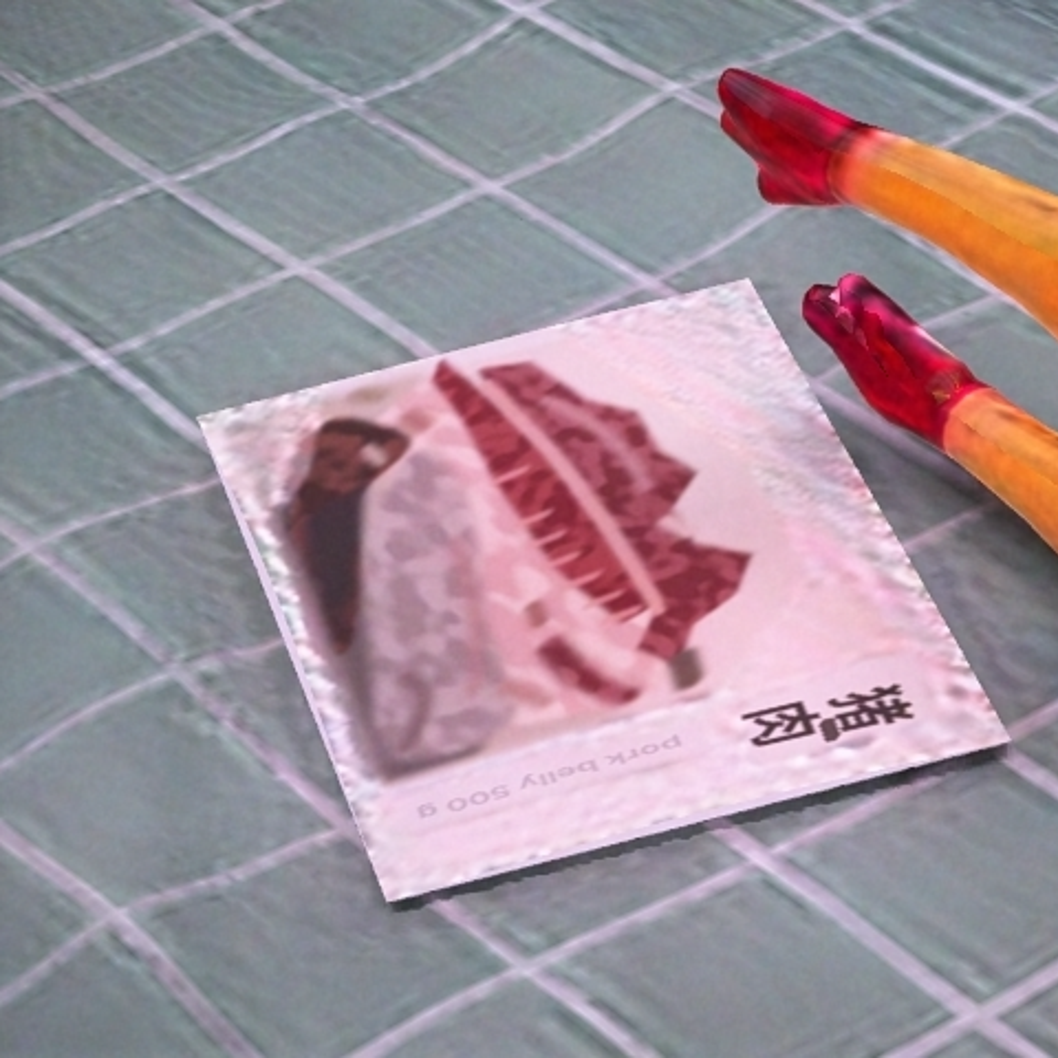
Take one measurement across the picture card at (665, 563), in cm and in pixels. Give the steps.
Physical size ≈ 9.0 cm
Endpoints: (291, 660), (879, 508)
Size in pixels = sqrt((879 - 291)^2 + (660 - 508)^2) = 607 px
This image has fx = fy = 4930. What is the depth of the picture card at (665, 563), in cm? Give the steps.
Distance from the camera = focal length * physical size / size in pixels = 4930 * 9.0 / 607 = 73.1 cm
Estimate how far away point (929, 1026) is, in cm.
63.4
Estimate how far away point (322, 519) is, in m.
0.754
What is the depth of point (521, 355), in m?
0.788
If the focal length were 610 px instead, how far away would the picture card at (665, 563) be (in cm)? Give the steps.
Distance from the camera = focal length * physical size / size in pixels = 610 * 9.0 / 607 = 9.0 cm
